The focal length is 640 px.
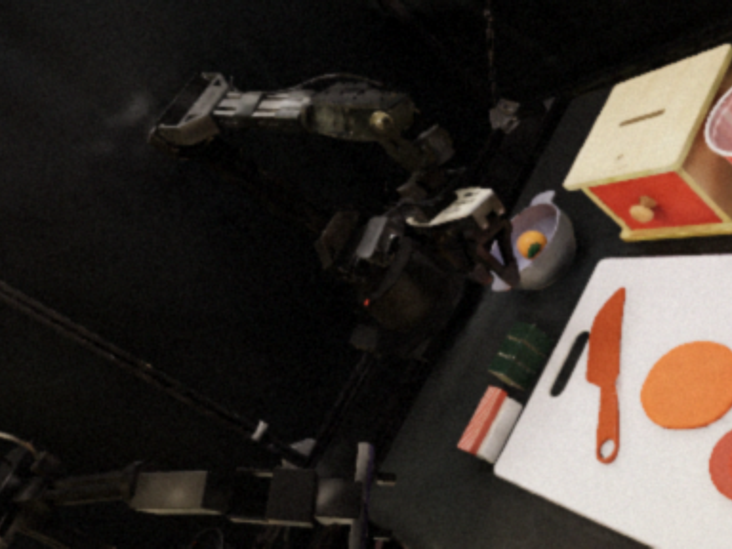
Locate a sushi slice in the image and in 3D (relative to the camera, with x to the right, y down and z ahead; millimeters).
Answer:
(530, 338), at (185, 72, 714)

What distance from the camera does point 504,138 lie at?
3.909ft

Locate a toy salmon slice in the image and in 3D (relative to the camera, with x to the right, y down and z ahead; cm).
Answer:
(496, 395), at (14.4, 13.3, 70.1)

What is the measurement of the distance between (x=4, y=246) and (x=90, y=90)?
0.818 ft

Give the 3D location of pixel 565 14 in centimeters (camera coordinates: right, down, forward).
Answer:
(29.3, -38.3, 93.2)

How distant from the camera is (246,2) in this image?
102.2 cm

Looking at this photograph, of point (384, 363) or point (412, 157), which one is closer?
point (412, 157)

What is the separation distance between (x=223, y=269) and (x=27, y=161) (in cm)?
30.8

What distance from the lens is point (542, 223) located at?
854 millimetres

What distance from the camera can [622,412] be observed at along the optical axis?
579 mm

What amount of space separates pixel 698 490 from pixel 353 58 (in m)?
0.864

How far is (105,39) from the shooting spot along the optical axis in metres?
0.947

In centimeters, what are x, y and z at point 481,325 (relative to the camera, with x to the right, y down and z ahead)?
(15.8, 6.9, 87.3)

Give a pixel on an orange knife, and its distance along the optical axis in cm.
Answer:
[609, 357], 62.8 cm

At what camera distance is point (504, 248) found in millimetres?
691

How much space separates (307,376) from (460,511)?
0.431 m

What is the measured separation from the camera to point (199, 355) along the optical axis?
3.211 ft

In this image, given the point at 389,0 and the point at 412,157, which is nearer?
the point at 412,157

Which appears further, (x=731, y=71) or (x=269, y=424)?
(x=269, y=424)

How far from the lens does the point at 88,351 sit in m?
0.921

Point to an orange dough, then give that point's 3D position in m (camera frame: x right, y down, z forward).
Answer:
[668,397], at (0.259, 0.105, 0.537)
